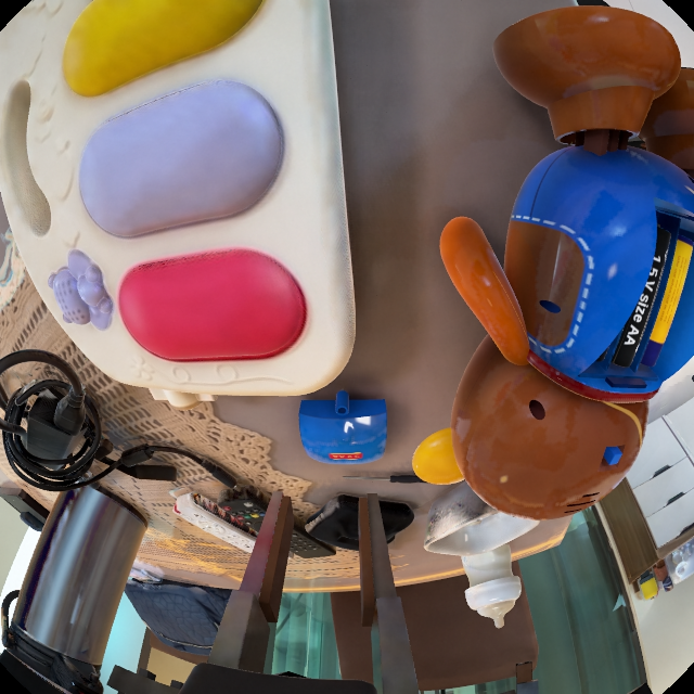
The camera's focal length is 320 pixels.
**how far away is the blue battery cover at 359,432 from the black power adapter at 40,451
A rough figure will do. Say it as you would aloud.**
twenty-eight centimetres

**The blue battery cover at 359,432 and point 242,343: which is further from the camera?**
the blue battery cover at 359,432

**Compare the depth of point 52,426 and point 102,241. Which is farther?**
point 52,426

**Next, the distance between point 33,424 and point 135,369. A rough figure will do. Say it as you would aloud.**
fourteen centimetres

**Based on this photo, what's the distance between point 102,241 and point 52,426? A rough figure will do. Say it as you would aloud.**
seventeen centimetres

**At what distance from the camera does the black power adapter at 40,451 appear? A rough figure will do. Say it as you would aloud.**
eighteen centimetres

